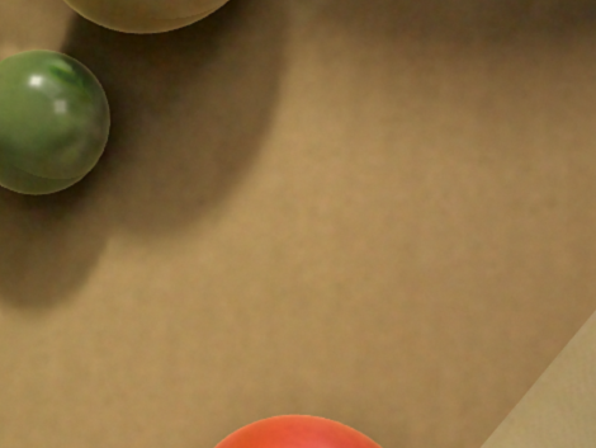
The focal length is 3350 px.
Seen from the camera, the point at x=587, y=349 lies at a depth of 0.55 m.
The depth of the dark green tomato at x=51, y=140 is 0.74 m.
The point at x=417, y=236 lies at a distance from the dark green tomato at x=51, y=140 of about 0.08 m.
